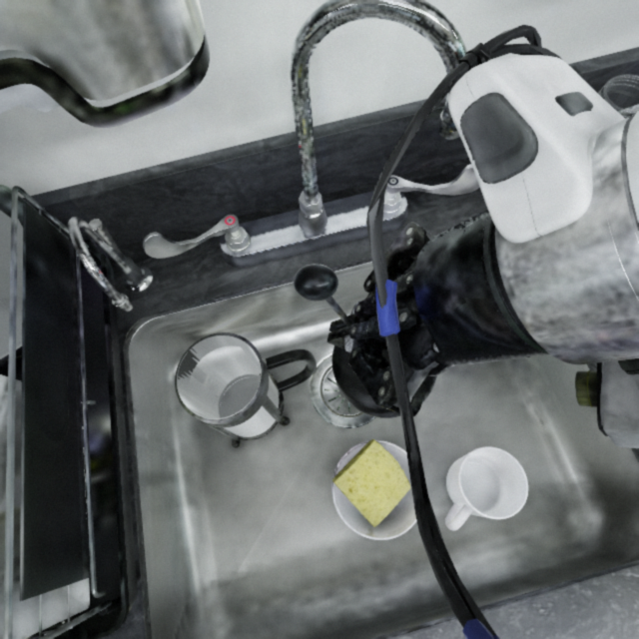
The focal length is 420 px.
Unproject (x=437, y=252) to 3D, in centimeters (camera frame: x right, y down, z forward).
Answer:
(5.8, -3.3, 20.4)

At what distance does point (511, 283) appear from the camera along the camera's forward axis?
0.159 m

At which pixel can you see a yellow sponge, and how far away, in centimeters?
(375, 488), 52.8 centimeters

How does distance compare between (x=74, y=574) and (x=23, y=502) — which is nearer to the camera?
(x=23, y=502)

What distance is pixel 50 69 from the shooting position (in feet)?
0.593

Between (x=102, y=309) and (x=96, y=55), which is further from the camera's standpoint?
(x=102, y=309)

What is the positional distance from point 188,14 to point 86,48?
5.0cm

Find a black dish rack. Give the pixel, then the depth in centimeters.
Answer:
(63, 538), 33.8 centimeters

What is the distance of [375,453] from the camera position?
1.742ft

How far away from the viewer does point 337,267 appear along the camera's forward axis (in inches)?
21.41

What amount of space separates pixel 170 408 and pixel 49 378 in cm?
25.3

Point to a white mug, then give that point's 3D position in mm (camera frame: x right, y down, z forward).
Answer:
(494,494), at (234, 234, 556)

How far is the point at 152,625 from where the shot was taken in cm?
42.2

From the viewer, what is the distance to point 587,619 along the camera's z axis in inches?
15.16

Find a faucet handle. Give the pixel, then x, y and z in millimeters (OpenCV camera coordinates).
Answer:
(156, 246), at (-179, -81, 457)

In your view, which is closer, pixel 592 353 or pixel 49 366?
pixel 592 353

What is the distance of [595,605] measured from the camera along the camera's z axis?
0.389 meters

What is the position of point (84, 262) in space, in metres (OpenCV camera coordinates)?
(-0.214, -0.052, 0.379)

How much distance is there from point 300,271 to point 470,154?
0.388ft

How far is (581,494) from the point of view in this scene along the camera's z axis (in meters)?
0.546

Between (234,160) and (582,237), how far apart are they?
429mm
